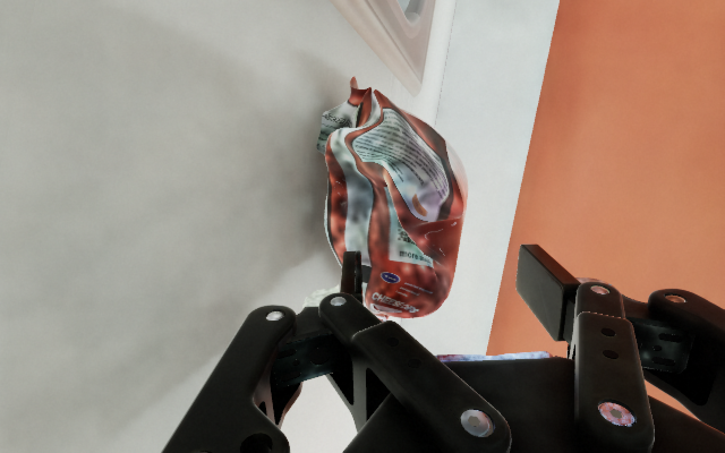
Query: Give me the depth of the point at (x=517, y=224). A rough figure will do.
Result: Approximately 0.45 m.
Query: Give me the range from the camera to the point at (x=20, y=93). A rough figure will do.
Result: Approximately 0.06 m.
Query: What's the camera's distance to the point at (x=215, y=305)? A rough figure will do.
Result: Approximately 0.12 m.
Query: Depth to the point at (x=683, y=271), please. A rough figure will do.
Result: Approximately 0.41 m.
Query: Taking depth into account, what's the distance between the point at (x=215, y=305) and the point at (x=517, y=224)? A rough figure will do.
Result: Approximately 0.39 m.
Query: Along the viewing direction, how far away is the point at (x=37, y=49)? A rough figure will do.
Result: Approximately 0.06 m.
